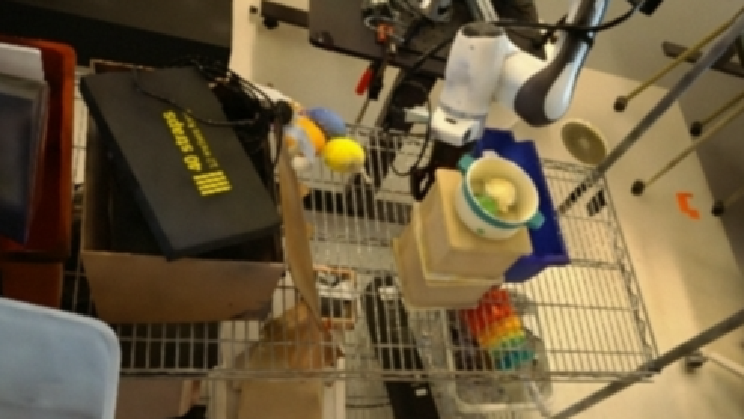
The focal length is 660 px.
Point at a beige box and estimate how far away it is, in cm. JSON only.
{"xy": [458, 263], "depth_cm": 109.2}
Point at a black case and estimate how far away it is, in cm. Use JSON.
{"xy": [219, 193], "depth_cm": 85.5}
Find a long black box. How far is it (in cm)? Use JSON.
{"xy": [410, 400], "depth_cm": 164.4}
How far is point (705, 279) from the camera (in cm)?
273.8
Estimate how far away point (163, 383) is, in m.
1.51
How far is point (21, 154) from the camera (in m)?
0.72
